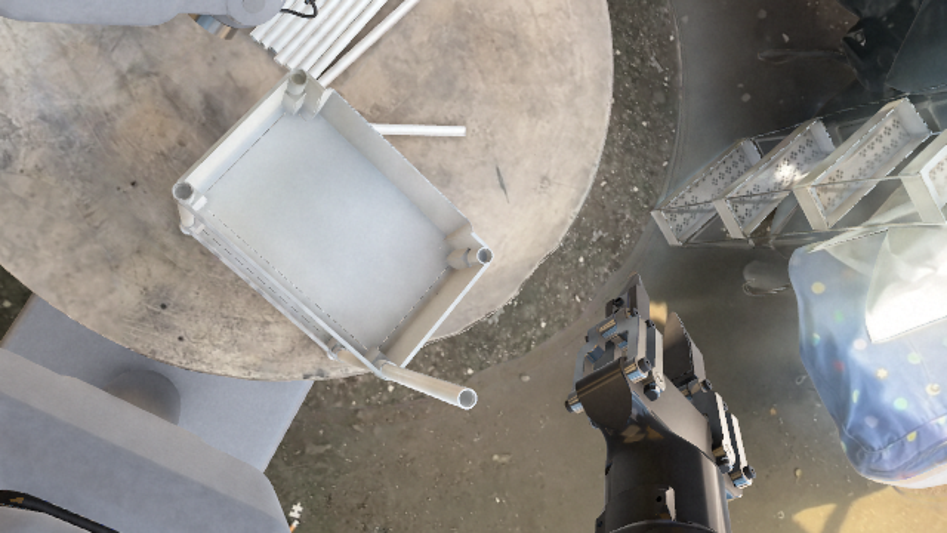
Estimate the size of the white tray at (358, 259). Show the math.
True size ≈ 27.7 cm
Edges: (232, 126), (448, 314)
Size in pixels = sqrt((448 - 232)^2 + (314 - 126)^2) = 286 px
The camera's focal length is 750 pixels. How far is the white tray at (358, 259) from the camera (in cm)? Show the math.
Distance from the camera = focal length * true size / size in pixels = 750 * 27.7 / 286 = 72.6 cm
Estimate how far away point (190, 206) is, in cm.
67.3
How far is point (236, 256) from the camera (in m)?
0.99
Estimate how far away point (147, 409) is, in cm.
86.1
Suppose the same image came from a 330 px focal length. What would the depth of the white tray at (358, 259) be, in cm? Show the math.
Distance from the camera = focal length * true size / size in pixels = 330 * 27.7 / 286 = 32.0 cm
